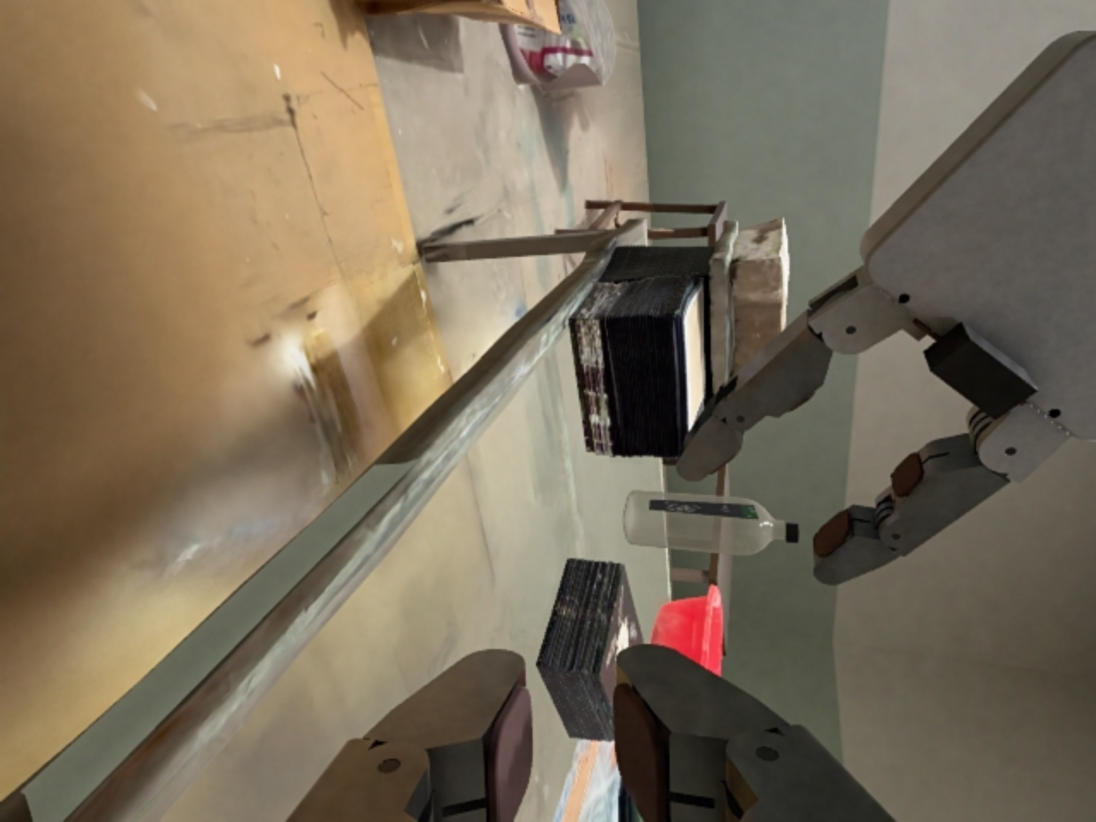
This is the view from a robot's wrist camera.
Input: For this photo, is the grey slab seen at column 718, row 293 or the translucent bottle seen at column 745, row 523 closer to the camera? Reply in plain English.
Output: The grey slab sits closer.
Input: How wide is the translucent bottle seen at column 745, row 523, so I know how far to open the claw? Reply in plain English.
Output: It measures about 0.081 meters.
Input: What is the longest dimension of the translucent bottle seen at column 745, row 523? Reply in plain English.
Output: About 0.224 meters.
